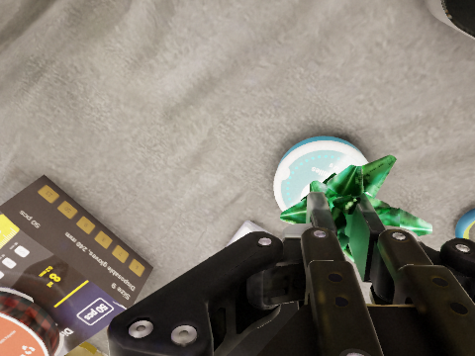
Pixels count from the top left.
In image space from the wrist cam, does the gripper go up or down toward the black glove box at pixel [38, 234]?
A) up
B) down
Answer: B)
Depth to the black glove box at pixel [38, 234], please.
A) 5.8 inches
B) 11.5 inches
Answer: B)
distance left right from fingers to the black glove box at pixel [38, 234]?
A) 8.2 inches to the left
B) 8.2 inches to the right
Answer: A)
